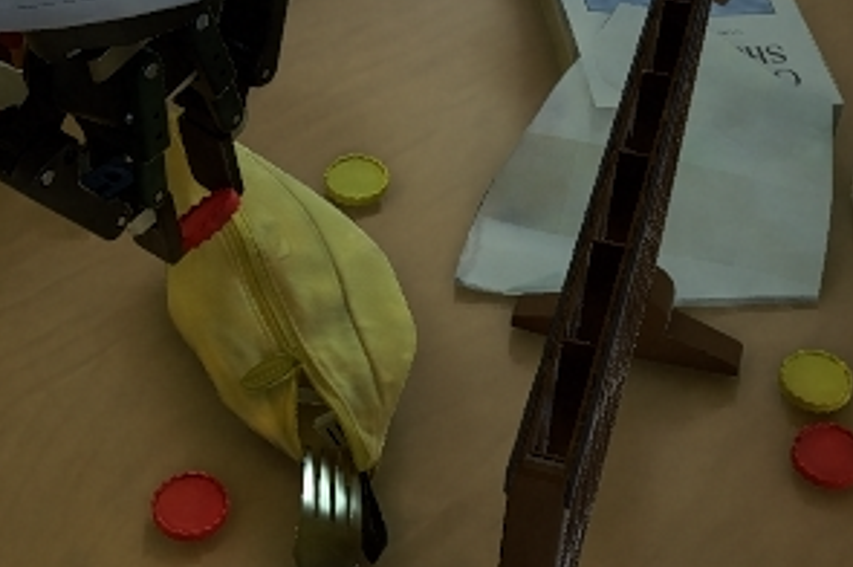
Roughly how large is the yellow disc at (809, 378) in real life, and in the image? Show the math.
Physical size ≈ 3.2 cm
Edges: (782, 364), (849, 398)
Size in the image = √((849 - 782)² + (398 - 364)²) = 75 px
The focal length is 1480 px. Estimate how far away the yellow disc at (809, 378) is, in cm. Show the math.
Distance = focal length · physical size / size in the image = 1480 · 3.2 / 75 = 63.1 cm
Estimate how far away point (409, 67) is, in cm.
79.7
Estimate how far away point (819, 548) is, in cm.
60.4
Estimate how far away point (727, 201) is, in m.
0.708
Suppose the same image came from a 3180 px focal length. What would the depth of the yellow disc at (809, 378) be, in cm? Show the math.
Distance = focal length · physical size / size in the image = 3180 · 3.2 / 75 = 135.7 cm
